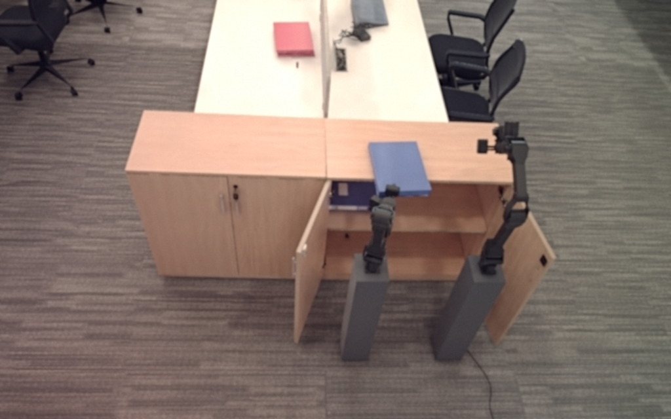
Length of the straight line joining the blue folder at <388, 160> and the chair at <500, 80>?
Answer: The real-world distance between the blue folder at <388, 160> and the chair at <500, 80> is approximately 5 feet.
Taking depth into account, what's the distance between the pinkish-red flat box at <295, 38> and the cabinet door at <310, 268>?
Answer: The distance from the pinkish-red flat box at <295, 38> to the cabinet door at <310, 268> is 5 feet.
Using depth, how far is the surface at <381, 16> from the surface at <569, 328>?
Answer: The Euclidean distance from the surface at <381, 16> to the surface at <569, 328> measures 7 feet.
